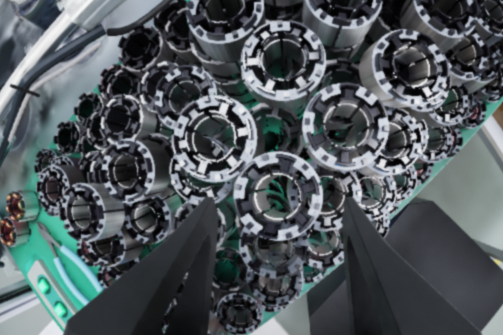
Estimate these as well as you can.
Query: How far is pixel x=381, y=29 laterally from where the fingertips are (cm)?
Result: right 5.8 cm
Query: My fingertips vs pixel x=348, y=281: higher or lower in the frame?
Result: higher
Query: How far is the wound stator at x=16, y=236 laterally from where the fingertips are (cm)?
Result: left 32.4 cm
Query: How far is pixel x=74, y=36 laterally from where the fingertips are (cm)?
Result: left 24.3 cm
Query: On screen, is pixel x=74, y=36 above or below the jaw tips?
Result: above
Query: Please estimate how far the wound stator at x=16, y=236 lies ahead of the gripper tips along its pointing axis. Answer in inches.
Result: about 2.0 in
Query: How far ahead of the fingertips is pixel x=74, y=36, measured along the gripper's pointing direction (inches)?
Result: about 8.4 in
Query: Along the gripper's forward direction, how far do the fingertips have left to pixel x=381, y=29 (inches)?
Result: about 3.8 in
